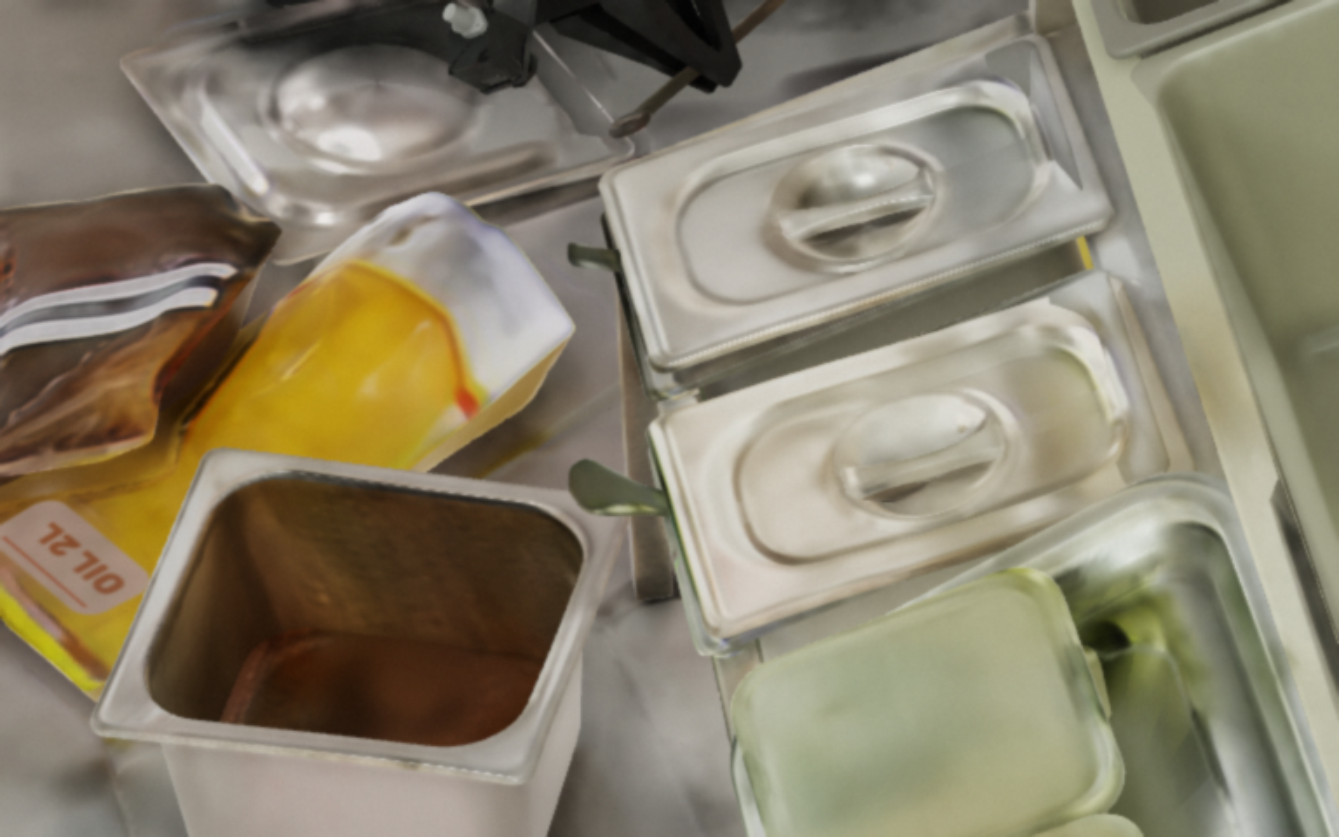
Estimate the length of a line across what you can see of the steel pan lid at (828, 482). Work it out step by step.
Physical size ≈ 16.1 cm
Edges: (674, 532), (1115, 392)
Size in pixels = √((1115 - 674)² + (532 - 392)²) = 463 px
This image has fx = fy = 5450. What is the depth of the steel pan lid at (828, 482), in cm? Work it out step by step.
Distance from the camera = focal length · physical size / size in pixels = 5450 · 16.1 / 463 = 189.5 cm
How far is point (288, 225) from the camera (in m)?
2.36
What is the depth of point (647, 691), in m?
2.18
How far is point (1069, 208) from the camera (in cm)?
195.8
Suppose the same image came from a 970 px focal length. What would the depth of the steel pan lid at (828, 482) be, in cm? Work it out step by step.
Distance from the camera = focal length · physical size / size in pixels = 970 · 16.1 / 463 = 33.7 cm
